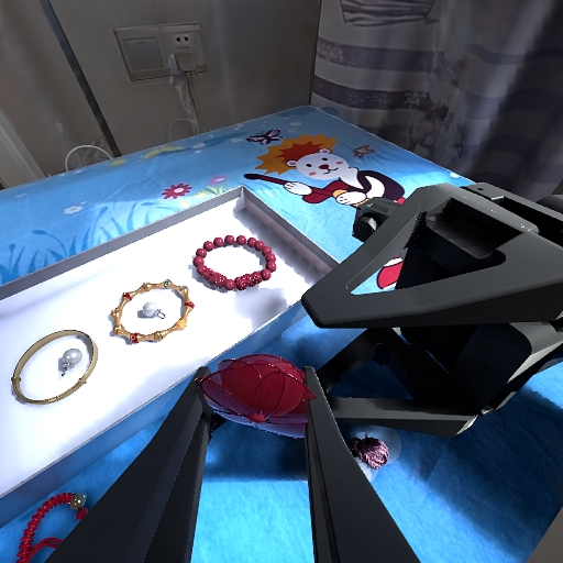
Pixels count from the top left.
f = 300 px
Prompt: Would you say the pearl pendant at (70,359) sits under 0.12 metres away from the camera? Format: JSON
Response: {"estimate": false}

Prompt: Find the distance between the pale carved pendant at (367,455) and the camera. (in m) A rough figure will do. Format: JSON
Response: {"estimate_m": 0.19}

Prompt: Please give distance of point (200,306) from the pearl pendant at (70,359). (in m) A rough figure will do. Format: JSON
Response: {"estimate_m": 0.11}

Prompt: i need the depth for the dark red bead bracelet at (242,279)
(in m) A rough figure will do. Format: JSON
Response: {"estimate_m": 0.29}

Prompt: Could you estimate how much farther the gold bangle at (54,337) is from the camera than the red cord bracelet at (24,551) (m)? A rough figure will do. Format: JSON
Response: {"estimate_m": 0.09}

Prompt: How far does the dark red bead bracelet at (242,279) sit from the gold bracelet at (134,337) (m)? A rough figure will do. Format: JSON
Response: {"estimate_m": 0.11}

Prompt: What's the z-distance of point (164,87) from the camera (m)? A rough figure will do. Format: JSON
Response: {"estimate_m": 0.73}

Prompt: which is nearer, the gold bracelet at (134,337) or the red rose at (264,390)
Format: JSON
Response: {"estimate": "red rose"}

